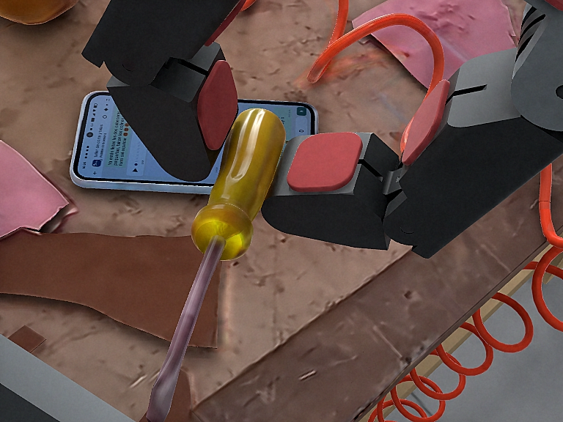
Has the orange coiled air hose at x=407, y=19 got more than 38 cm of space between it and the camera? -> Yes.
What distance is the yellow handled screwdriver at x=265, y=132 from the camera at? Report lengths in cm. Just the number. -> 37.2
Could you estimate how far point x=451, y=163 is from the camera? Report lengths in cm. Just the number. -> 31.2
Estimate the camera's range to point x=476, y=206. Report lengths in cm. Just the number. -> 32.6
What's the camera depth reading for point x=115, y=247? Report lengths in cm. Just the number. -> 53.3
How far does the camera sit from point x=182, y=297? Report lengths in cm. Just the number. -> 52.1
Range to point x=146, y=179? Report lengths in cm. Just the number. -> 56.3
